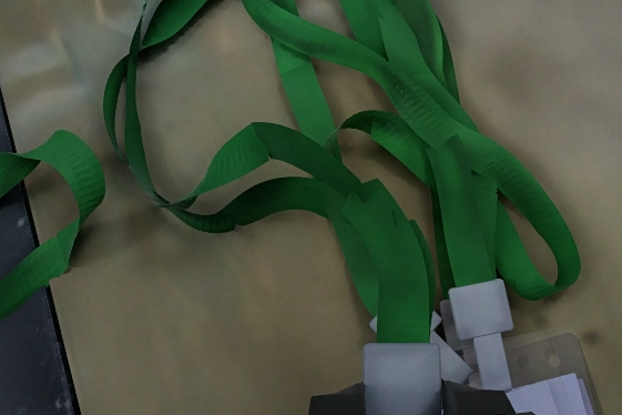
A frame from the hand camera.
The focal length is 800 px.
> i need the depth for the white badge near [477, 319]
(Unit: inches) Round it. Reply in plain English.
Estimated at 12 in.
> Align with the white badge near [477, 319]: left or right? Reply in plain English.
It's right for the white badge near [477, 319].
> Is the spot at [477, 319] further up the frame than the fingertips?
Yes.
